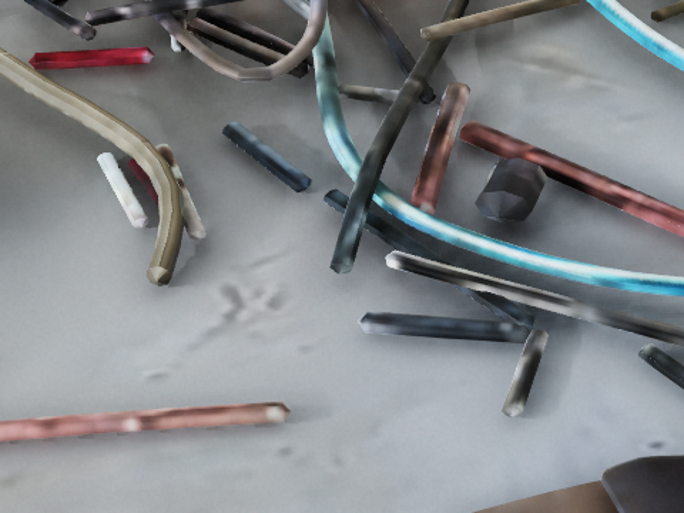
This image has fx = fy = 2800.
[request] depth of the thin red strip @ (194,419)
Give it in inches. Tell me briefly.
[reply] Roughly 20.5 in.
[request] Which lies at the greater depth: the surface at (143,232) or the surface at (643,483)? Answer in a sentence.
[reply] The surface at (143,232) is deeper.
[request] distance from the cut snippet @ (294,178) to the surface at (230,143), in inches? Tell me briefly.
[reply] Around 1.0 in.
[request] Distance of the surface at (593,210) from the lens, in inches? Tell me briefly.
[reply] Roughly 22.9 in.
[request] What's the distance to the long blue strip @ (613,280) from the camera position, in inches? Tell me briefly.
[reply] 21.5 in, roughly.
